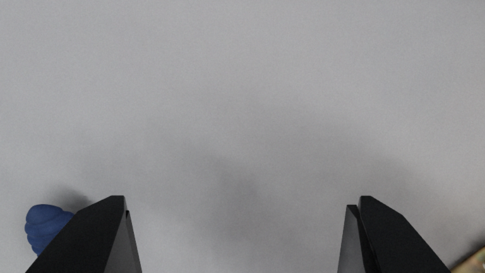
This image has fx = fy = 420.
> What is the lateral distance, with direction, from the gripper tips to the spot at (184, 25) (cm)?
left by 1.7 cm
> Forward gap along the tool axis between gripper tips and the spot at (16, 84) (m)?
around 0.058 m
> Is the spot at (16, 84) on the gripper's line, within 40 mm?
no
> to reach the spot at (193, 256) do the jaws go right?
no
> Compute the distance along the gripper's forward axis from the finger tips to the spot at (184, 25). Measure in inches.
around 2.4 in
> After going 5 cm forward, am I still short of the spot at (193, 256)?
no
